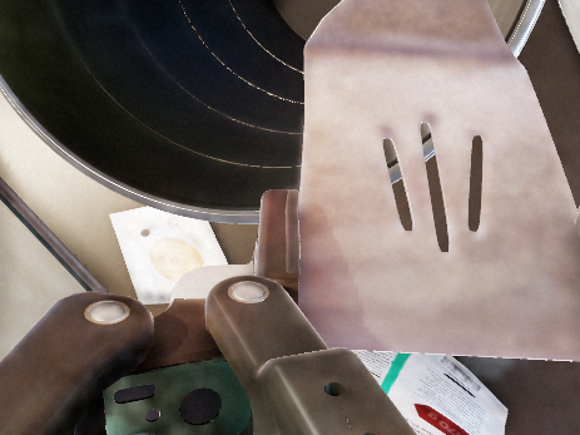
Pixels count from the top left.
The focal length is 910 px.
1. What distance is the metal turner at column 409, row 301 from the camera at?
0.151 m
2. The spot at pixel column 165, row 385 — depth?
0.120 m
3. From the metal turner at column 409, row 301, how far is the spot at pixel column 165, row 385?
0.049 m
4. How do the spot at pixel column 63, row 203 and the spot at pixel column 306, row 202 compare, which is closer to the camera?
the spot at pixel column 306, row 202
5. What distance is the spot at pixel column 391, row 271 from the camera at?
0.157 m
